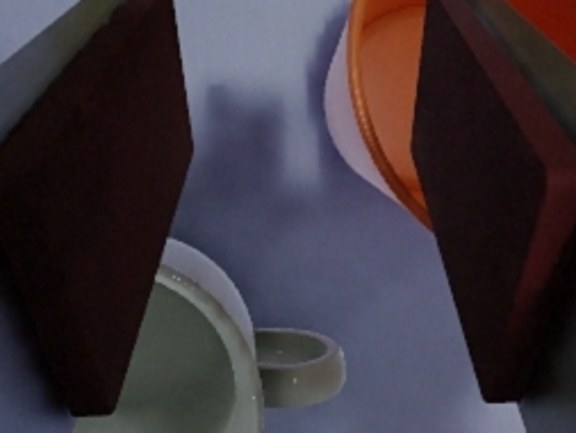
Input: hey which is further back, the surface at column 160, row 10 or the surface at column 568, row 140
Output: the surface at column 160, row 10
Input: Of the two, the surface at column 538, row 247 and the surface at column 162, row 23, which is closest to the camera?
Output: the surface at column 538, row 247
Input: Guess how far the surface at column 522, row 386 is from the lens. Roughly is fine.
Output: 2 inches
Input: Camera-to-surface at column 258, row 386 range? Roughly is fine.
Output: 6 inches
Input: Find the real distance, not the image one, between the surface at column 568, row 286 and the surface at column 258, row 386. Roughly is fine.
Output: 5 inches
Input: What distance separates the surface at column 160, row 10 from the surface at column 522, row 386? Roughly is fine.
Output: 2 inches
